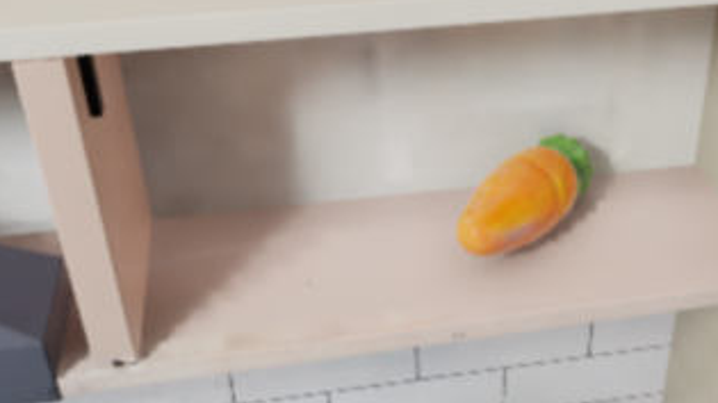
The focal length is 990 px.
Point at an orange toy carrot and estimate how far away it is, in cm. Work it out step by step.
Pixel: (543, 174)
Endpoints: (494, 168), (551, 225)
Span in pixels = sqrt((551 - 494)^2 + (225 - 168)^2) = 81 px
Actual span ≈ 3.5 cm
Depth = focal length * actual span / span in pixels = 990 * 3.5 / 81 = 42.8 cm
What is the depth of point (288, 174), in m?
0.463
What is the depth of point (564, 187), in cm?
43.6
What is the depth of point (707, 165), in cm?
49.2
